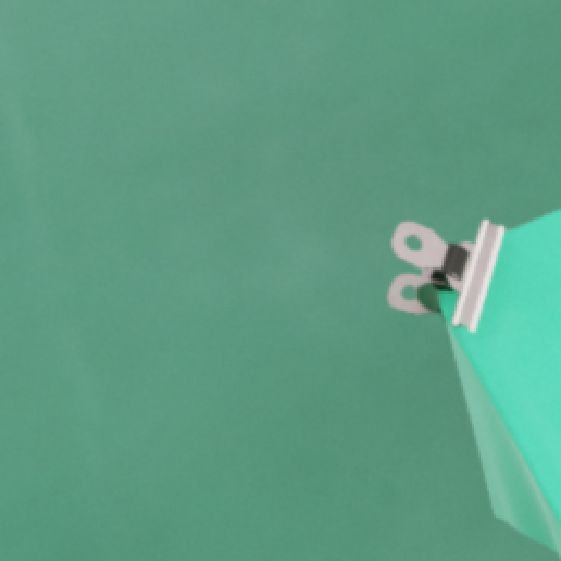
Give an estimate of the distance between pixel (496, 377) and the bulldog clip at (446, 272). Measure in meters. -> 0.07 m
What distance is pixel (359, 301) from the camera at? Measure in meters. -> 1.76 m
Which is at less depth: pixel (496, 377) or pixel (242, 125)? -> pixel (496, 377)
Would you say the bulldog clip at (446, 272) is behind pixel (390, 72), depth-wise, from the camera's view? -> no
Camera-wise, pixel (266, 68) or pixel (455, 268), which is closer? -> pixel (455, 268)
Let me know the depth of pixel (70, 520). Measure in meters. -> 1.64 m
